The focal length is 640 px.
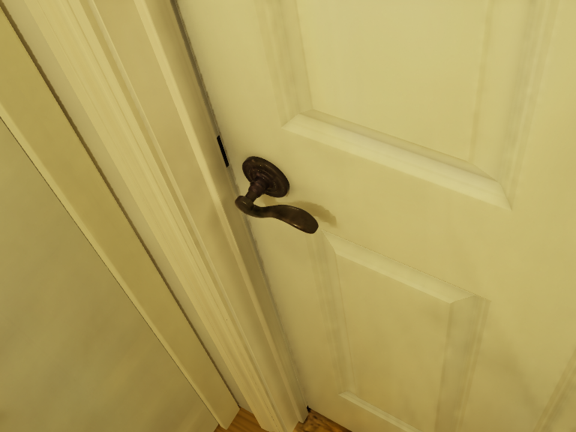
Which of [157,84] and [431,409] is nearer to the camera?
[157,84]

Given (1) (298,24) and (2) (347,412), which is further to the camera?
(2) (347,412)

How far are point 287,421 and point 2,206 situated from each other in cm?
91.5

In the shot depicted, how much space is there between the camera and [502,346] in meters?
0.79

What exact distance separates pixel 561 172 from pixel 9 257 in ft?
2.05

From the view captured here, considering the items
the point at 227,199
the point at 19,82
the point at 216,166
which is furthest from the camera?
the point at 227,199

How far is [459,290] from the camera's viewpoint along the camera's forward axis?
2.521 feet

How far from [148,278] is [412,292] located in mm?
432

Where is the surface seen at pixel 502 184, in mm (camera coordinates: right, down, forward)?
(195, -29, 583)

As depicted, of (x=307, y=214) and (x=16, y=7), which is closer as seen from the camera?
(x=16, y=7)

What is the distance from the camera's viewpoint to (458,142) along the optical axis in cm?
55.9

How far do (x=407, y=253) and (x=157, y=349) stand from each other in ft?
1.96

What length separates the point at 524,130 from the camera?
512mm

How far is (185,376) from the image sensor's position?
1293mm

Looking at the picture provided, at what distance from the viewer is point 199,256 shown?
87.2cm

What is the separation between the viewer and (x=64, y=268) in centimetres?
87.5

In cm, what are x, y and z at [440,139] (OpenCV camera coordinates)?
(13.5, -6.7, 56.9)

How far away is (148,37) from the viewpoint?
2.035ft

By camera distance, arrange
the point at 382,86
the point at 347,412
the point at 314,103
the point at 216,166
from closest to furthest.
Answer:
the point at 382,86
the point at 314,103
the point at 216,166
the point at 347,412

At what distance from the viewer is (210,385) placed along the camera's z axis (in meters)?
1.37

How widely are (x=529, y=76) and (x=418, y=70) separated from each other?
3.46 inches

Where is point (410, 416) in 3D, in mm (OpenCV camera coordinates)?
(226, 369, 1185)

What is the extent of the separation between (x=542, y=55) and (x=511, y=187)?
15.3 centimetres
